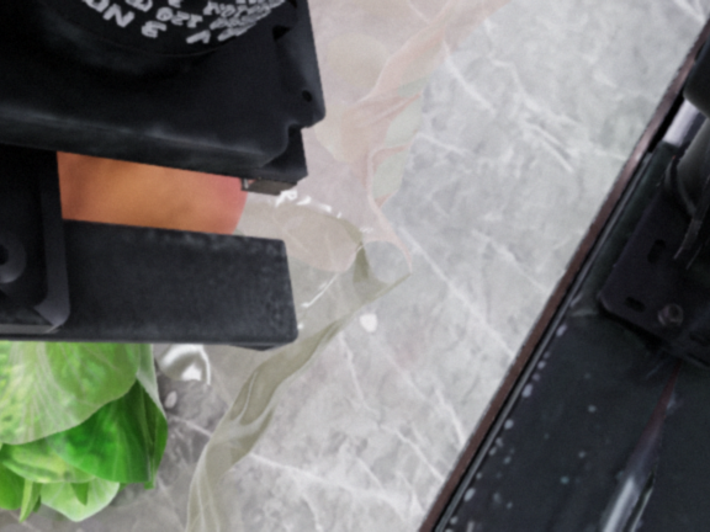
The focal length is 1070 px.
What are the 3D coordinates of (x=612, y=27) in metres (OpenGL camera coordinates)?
(0.154, 0.143, -0.643)

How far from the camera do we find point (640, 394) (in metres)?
0.53

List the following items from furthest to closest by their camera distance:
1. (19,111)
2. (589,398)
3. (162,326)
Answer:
(589,398), (162,326), (19,111)

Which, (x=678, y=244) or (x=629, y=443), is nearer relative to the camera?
(x=629, y=443)

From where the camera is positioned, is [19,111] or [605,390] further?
[605,390]

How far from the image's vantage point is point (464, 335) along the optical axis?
1.784 feet

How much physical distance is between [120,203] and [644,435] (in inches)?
14.34

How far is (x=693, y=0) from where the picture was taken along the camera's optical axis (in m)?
0.66

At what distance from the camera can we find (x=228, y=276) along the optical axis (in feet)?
0.65

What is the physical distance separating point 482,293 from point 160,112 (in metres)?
0.40

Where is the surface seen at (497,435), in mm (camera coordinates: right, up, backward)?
(69, -82, -519)

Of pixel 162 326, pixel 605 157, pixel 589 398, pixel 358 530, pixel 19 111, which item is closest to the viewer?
pixel 19 111

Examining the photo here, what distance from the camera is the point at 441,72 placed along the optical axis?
62.2 cm

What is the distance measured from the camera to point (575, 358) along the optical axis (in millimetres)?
539

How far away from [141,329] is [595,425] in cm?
37.9

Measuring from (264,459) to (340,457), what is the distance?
3.7cm

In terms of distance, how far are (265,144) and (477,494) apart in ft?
1.16

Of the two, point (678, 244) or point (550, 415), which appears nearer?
point (550, 415)

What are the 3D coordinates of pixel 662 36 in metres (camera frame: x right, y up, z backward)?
(0.183, 0.137, -0.642)

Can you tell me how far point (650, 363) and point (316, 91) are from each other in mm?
380

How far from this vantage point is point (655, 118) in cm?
63.1

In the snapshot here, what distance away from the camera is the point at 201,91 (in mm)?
176

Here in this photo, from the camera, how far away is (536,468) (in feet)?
1.68
